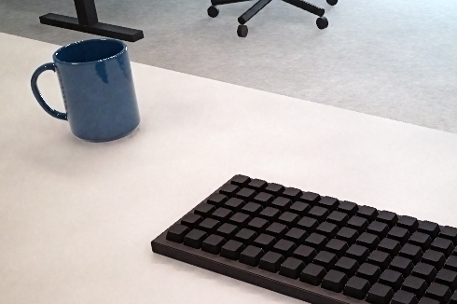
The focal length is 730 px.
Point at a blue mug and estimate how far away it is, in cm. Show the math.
Location: (109, 97)
Edge pixels: (74, 42), (93, 142)
Apparent size = √((93 − 74)² + (142 − 42)²) = 102 px
True size ≈ 11.7 cm
Depth = focal length × true size ÷ apparent size = 730 × 11.7 ÷ 102 = 83.7 cm
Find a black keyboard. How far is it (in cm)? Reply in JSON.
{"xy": [417, 292], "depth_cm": 54.2}
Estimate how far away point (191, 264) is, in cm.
61.3
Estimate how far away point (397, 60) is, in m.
2.974
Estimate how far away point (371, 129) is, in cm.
81.8
